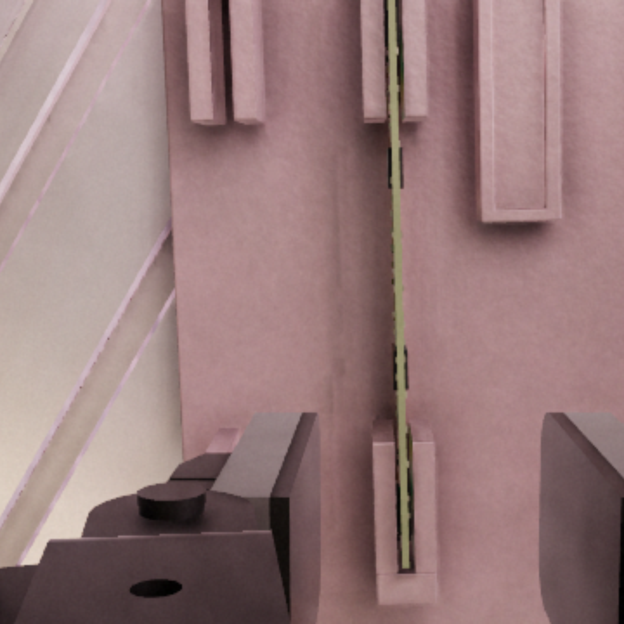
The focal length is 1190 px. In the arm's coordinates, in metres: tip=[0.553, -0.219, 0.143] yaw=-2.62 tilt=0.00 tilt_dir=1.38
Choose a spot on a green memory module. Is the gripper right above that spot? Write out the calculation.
Green memory module: at (397, 175)
Going straight down, the gripper lands at: (399, 333)
Error right in the image: about -0.001 m
Error up in the image: about 0.035 m
Image right, in the arm's axes = (cos(yaw), sin(yaw)) = (cos(-2.62), sin(-2.62)) = (-0.867, -0.498)
Image up, in the arm's axes = (-sin(yaw), cos(yaw)) = (0.498, -0.867)
Move = error right * image right + error up * image up = -0.001 * (-0.867, -0.498) + 0.035 * (0.498, -0.867) = (0.018, -0.030) m
New position = tip + move = (0.553, -0.219) + (0.018, -0.030) = (0.571, -0.249) m
Distance to move = sqrt(0.018^2 + (-0.030)^2) = 0.035 m
Lined up (within 0.02 m)? 0.035 >= 0.02, so no
